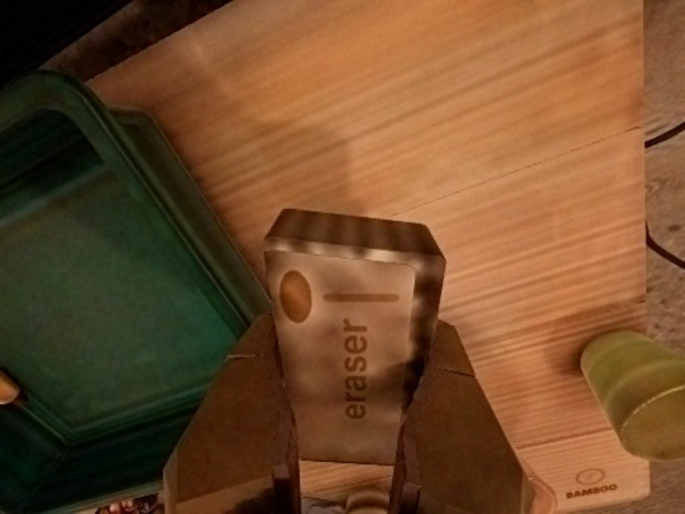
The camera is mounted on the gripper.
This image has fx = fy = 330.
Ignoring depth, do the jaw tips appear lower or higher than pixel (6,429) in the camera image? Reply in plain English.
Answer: In the camera image, the jaw tips appear higher than pixel (6,429).
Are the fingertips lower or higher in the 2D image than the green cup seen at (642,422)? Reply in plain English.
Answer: The fingertips are higher in the 2D image.
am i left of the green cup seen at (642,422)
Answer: Yes.
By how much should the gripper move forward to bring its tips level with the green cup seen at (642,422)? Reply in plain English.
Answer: Around 4.3 cm to go.
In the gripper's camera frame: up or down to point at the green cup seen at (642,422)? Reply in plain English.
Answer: Down, in its own frame.
